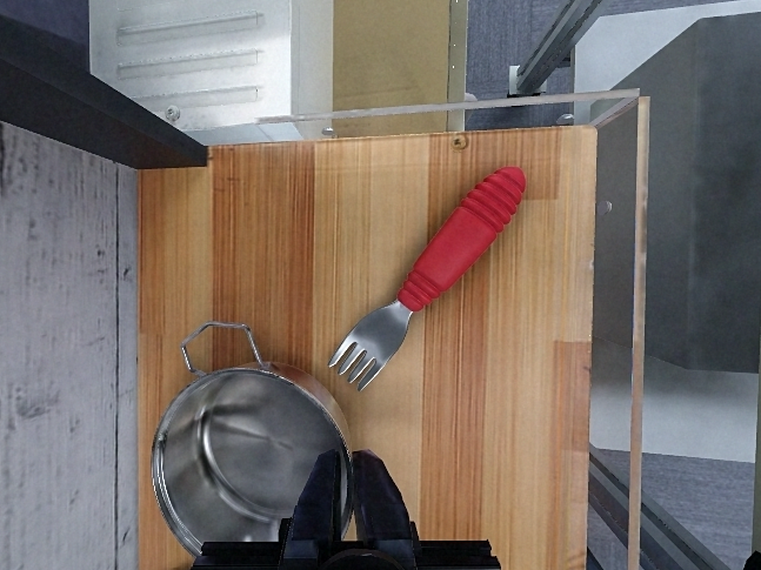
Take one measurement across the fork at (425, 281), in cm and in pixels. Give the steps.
Real size ~ 12.4 cm
Opposite edges: (357, 362), (521, 169)
Size in the image = sqrt((521 - 357)**2 + (362 - 169)**2) = 253 px
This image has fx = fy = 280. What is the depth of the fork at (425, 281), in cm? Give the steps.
Distance from the camera = focal length * real size / size in the image = 280 * 12.4 / 253 = 13.7 cm
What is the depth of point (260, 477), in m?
0.165
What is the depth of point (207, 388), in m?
0.160
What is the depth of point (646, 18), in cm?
42.0
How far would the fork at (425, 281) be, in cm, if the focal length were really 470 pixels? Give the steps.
Distance from the camera = focal length * real size / size in the image = 470 * 12.4 / 253 = 23.0 cm
